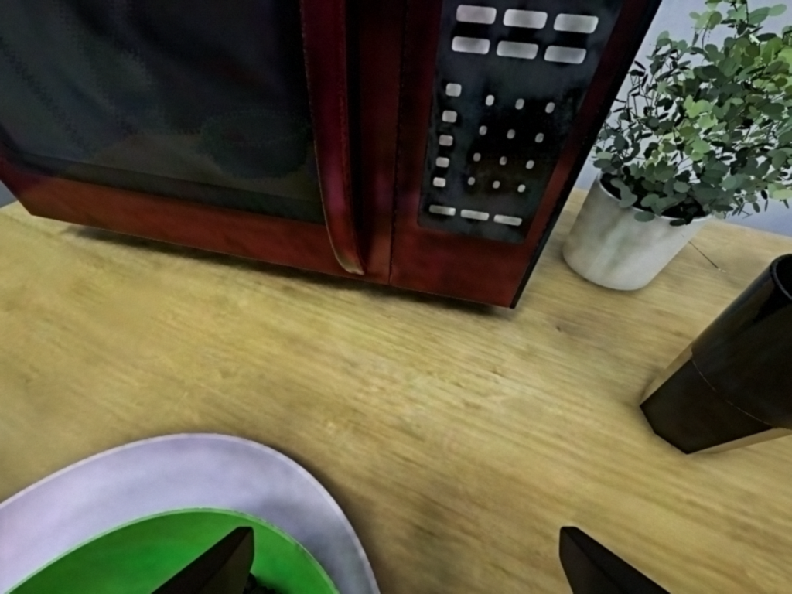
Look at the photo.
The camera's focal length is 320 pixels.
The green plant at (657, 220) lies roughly 31.1 cm from the fingertips.
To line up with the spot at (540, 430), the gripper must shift right.
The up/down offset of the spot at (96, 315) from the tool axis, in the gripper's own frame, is 4.0 cm up.
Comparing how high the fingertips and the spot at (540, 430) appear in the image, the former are lower.
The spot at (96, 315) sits 33.1 cm from the gripper's fingertips.
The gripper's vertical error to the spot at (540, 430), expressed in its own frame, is 3.6 cm down.
